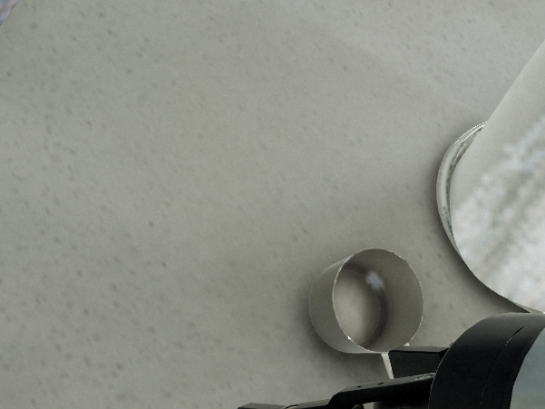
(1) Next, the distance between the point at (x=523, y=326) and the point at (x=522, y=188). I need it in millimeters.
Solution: ~338 millimetres
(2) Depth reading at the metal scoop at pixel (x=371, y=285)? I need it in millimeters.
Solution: ~1040 millimetres
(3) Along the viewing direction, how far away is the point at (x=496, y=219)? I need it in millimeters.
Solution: ~1045 millimetres
